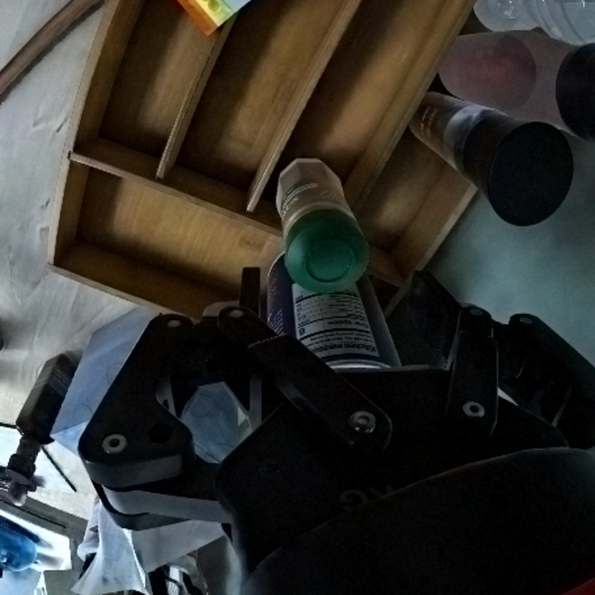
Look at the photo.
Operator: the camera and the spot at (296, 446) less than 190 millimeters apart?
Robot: Yes.
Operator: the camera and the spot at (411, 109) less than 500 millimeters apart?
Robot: Yes.
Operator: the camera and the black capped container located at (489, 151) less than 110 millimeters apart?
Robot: No.
